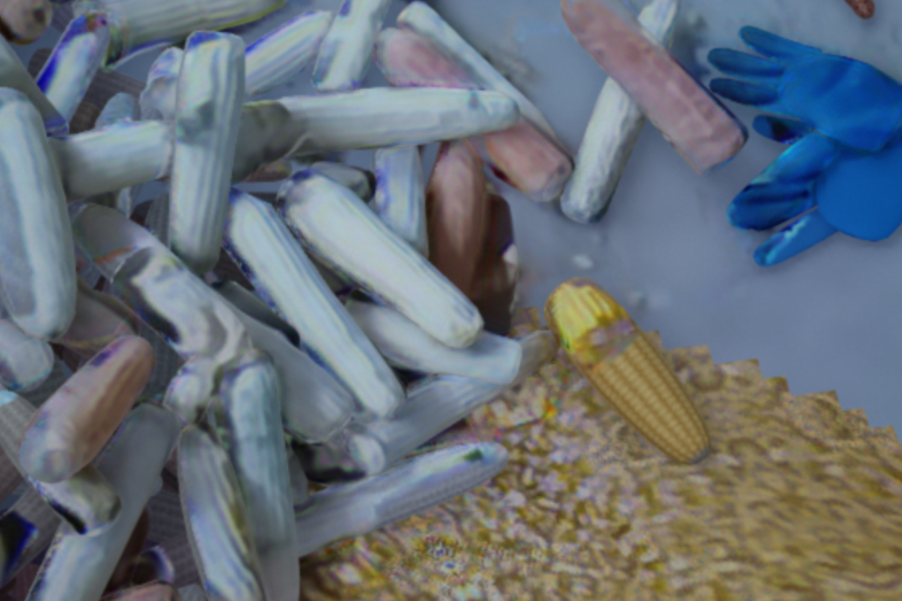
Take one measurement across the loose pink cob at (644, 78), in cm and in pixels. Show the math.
Physical size: about 4.3 cm
Opposite edges: (628, 95), (670, 53)
Size in pixels = sqrt((670 - 628)^2 + (95 - 53)^2) = 59 px
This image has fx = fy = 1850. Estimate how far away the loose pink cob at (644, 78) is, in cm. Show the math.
Depth = focal length * physical size / size in pixels = 1850 * 4.3 / 59 = 134.8 cm
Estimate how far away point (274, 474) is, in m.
1.11
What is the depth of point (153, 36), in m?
1.36
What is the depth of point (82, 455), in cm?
101.2
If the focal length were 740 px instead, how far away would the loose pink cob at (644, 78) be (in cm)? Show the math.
Depth = focal length * physical size / size in pixels = 740 * 4.3 / 59 = 53.9 cm
